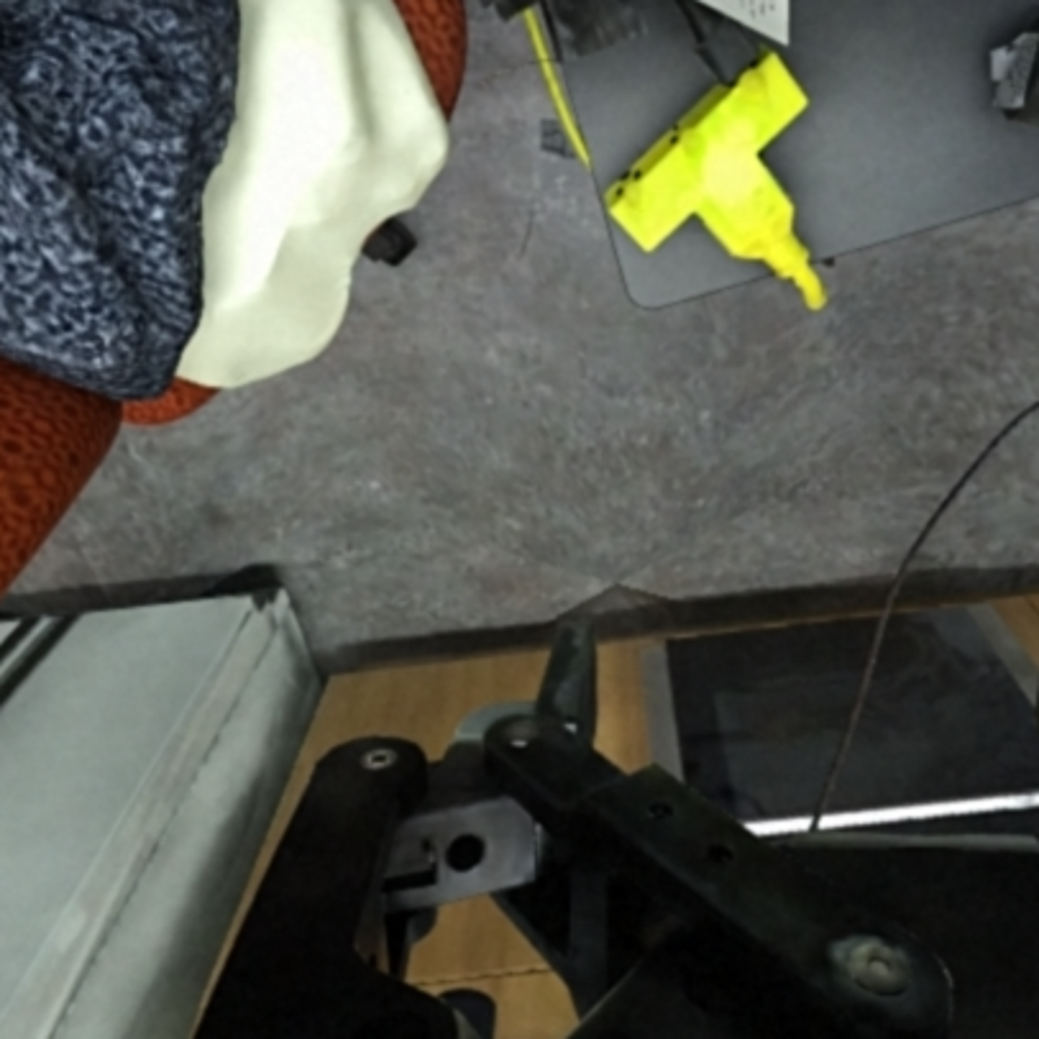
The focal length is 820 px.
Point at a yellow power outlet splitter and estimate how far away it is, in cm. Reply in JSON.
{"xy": [733, 116], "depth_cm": 40.3}
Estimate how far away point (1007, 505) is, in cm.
147.1
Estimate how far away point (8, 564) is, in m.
0.525
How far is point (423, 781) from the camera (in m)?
0.108
